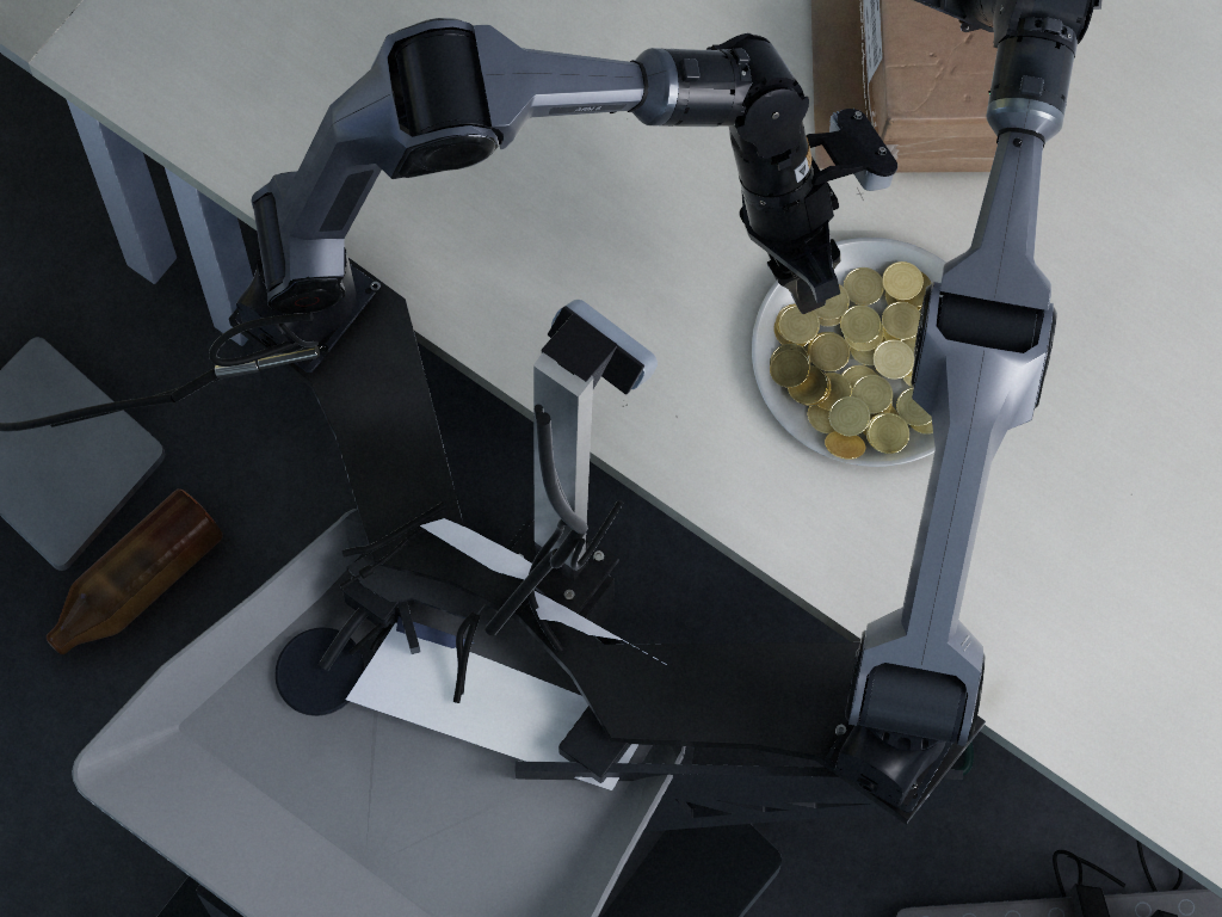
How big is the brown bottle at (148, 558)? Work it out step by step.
Physical size ≈ 20.9 cm
Endpoints: (52, 647), (203, 509)
Size in the image = sqrt((203 - 52)^2 + (647 - 509)^2) = 205 px
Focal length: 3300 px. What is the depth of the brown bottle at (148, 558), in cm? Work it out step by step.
Depth = focal length * physical size / size in the image = 3300 * 20.9 / 205 = 336.4 cm
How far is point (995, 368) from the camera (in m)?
2.378
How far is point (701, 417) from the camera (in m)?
2.727
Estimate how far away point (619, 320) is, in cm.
275.2
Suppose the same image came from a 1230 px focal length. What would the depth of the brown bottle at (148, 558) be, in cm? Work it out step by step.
Depth = focal length * physical size / size in the image = 1230 * 20.9 / 205 = 125.4 cm
